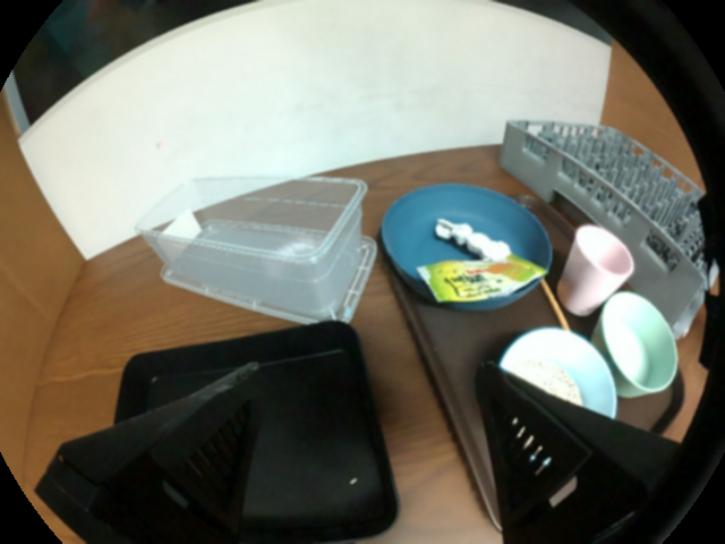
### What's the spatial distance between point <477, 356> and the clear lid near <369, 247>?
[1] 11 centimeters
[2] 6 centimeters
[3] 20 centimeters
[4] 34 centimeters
[3] 20 centimeters

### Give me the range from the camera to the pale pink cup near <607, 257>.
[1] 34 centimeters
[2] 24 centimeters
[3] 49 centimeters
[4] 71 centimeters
[2] 24 centimeters

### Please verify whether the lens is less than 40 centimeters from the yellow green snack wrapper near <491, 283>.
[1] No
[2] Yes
[2] Yes

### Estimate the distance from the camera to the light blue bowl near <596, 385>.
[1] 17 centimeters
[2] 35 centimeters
[1] 17 centimeters

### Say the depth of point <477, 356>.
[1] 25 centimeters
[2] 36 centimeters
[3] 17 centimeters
[1] 25 centimeters

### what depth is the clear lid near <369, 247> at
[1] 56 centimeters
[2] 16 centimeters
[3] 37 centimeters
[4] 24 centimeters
[3] 37 centimeters

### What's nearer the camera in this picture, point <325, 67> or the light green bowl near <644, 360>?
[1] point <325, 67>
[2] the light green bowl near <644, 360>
[2] the light green bowl near <644, 360>

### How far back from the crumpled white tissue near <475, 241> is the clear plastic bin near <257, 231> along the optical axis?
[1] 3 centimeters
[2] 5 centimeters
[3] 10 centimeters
[3] 10 centimeters

